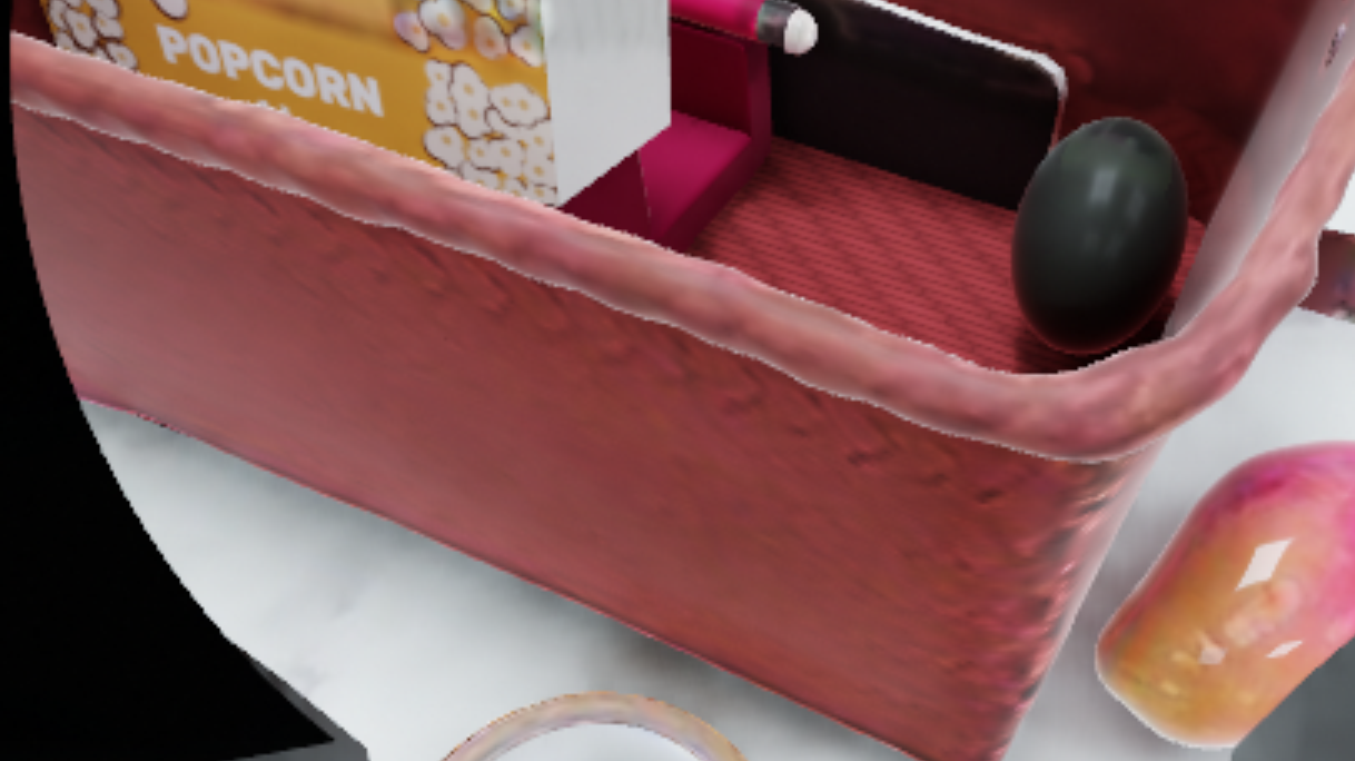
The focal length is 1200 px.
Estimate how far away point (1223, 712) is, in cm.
30.4
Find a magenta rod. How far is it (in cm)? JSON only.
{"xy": [759, 18], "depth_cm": 39.7}
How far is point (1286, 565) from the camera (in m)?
0.302
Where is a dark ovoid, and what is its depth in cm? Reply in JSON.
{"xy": [1126, 175], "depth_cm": 34.9}
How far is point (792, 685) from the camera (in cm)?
32.2
